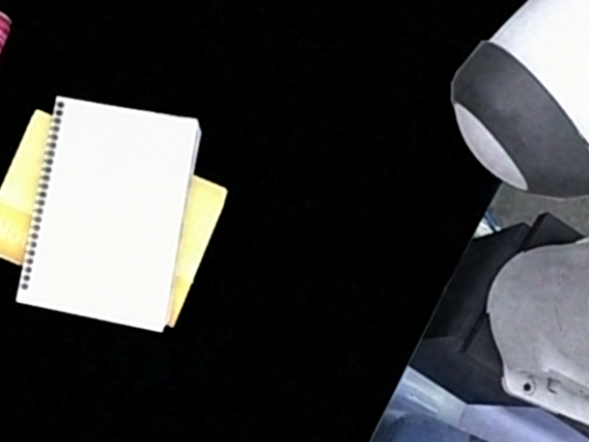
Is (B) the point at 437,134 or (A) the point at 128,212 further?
(B) the point at 437,134

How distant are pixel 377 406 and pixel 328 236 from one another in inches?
7.02

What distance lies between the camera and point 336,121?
138.9 centimetres

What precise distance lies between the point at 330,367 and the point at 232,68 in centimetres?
31.9

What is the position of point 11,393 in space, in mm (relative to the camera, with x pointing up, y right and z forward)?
(-168, -274, 1293)

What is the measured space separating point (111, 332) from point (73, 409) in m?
0.083

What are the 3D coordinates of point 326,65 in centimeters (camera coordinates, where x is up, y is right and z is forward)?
(16.1, 3.3, 139.4)

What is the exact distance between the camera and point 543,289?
4.187ft

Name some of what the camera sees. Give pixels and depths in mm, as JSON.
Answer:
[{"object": "white spiral notebook", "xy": [118, 217], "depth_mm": 1317}]

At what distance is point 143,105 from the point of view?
1352mm

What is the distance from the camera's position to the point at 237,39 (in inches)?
54.29

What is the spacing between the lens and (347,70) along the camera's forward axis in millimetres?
1398

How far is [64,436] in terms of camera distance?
1.298m

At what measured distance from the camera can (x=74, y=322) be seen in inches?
51.67

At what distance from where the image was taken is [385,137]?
1397mm

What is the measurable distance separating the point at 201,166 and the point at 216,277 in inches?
4.46
